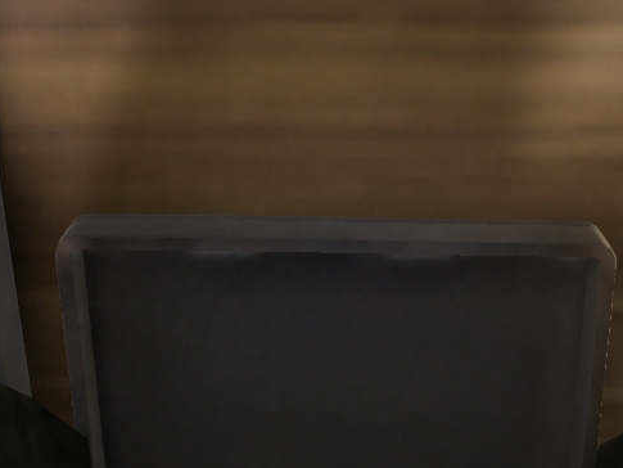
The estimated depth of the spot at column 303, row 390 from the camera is 3.8 inches.
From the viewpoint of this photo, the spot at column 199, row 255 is 3.6 inches away.
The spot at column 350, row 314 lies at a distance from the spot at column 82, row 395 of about 1.1 inches.
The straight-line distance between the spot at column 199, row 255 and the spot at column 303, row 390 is 0.7 inches.
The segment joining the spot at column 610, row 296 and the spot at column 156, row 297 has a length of 1.7 inches.
